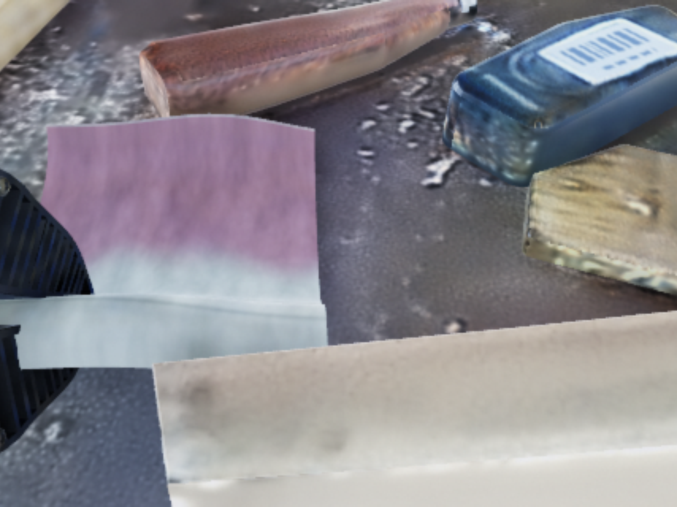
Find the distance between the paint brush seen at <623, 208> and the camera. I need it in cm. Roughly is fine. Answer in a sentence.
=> The camera is separated from the paint brush seen at <623, 208> by 25 centimetres.
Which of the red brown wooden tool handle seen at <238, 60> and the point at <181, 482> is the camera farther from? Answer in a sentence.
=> Between the red brown wooden tool handle seen at <238, 60> and the point at <181, 482>, the greater distance from the camera belongs to the red brown wooden tool handle seen at <238, 60>.
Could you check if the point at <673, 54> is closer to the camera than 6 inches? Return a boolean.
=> False
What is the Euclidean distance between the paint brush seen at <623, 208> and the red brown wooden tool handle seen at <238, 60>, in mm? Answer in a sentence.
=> A string stretched from the paint brush seen at <623, 208> to the red brown wooden tool handle seen at <238, 60> would measure 144 millimetres.
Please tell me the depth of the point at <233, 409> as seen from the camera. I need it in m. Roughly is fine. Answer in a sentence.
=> The range from the camera to the point at <233, 409> is 0.13 metres.
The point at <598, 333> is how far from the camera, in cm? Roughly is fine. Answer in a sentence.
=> The point at <598, 333> has a depth from the camera of 14 centimetres.
